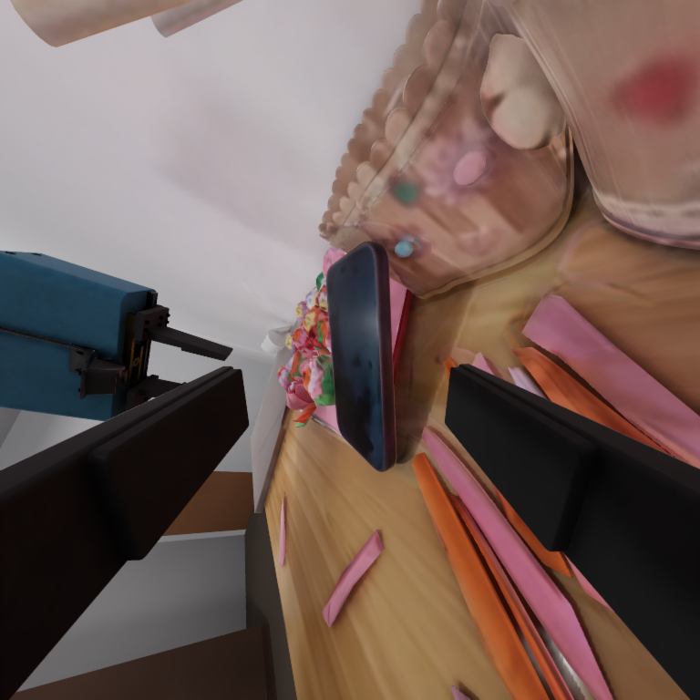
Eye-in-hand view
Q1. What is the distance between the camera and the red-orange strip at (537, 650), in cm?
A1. 6.8

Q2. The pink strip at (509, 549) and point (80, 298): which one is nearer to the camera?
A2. pink strip at (509, 549)

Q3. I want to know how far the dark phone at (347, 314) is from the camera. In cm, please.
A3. 14.9

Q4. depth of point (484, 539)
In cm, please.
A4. 8.9

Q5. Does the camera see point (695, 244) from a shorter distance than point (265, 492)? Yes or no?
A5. Yes.

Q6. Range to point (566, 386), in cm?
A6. 7.9

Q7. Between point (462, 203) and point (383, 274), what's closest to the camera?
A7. point (462, 203)

